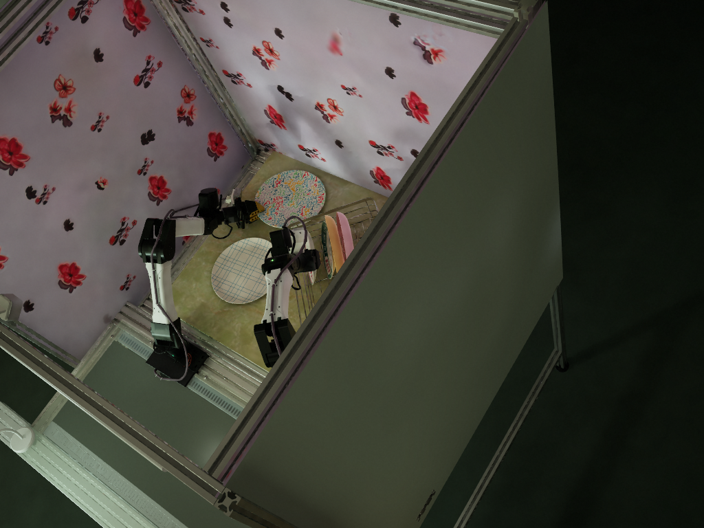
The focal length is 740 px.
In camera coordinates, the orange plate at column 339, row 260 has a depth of 2.21 m.
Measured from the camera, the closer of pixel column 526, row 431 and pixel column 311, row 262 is pixel column 311, row 262.
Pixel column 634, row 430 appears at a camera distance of 2.64 m.
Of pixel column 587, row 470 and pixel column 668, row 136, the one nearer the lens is pixel column 587, row 470.
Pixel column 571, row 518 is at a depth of 2.55 m.
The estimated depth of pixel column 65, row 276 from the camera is 2.30 m.
